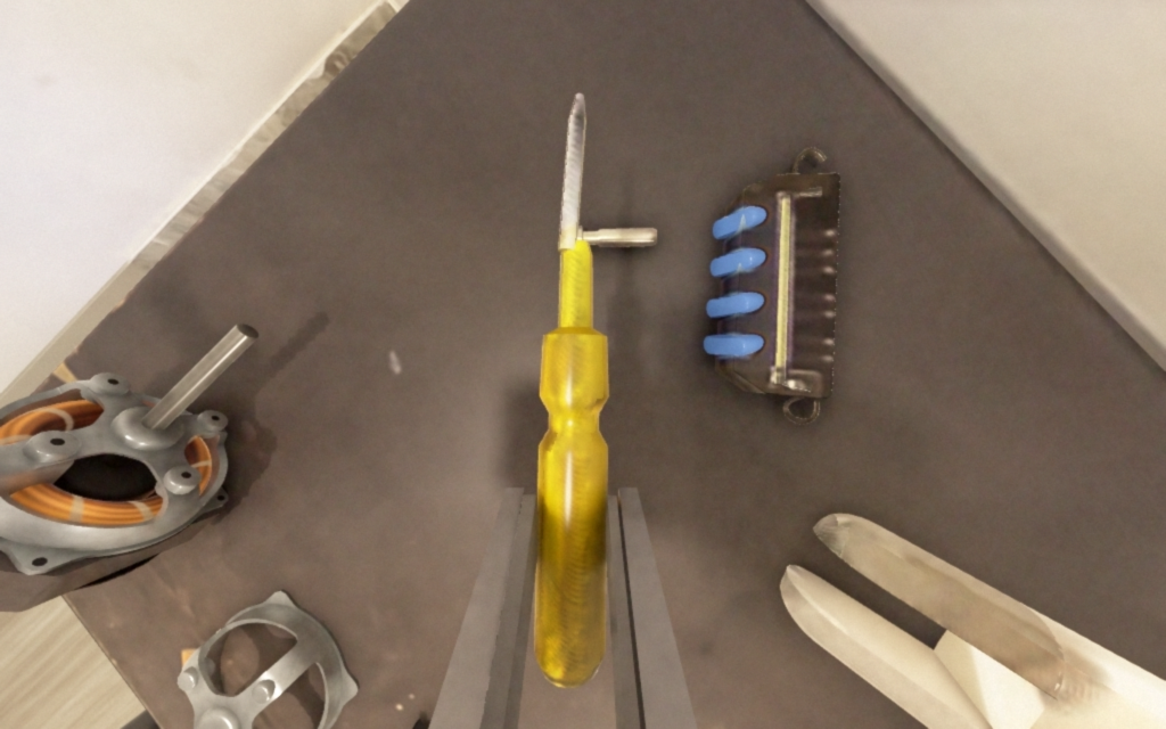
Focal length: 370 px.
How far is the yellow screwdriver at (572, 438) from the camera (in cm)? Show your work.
Physical size ≈ 13.2 cm
Endpoints: (569, 687), (578, 93)
Size in the image = √((578 - 569)² + (687 - 93)²) = 594 px
Distance from the camera = focal length · physical size / size in the image = 370 · 13.2 / 594 = 8.2 cm
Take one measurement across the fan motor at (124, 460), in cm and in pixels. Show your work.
Physical size ≈ 8.1 cm
Endpoints: (95, 374), (157, 555)
Size in the image = √((157 - 95)² + (555 - 374)²) = 191 px
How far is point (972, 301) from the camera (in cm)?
15.4
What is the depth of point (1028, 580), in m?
0.154
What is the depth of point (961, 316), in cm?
15.4
